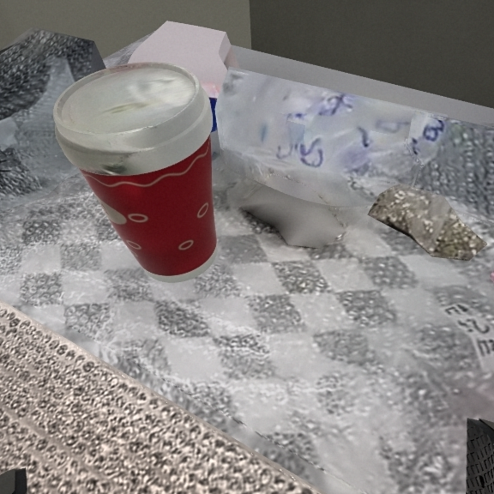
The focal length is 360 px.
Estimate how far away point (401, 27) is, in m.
1.252
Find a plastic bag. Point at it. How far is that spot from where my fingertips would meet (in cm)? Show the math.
Where the fingertips would meet: at (249, 461), depth ≈ 11.5 cm
Plastic bag: at (262, 113), depth ≈ 30.6 cm
Forward = object depth - fingertip depth = 30.6 - 11.5 = 19.1 cm
Right of the fingertips ≈ 0.7 cm
Down from the fingertips ≈ -18.2 cm
Total distance = √(forward² + right² + down²) = √(19.1² + 0.7² + (-18.2)²) = 26.4 cm
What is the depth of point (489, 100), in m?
1.234
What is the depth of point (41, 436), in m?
0.185
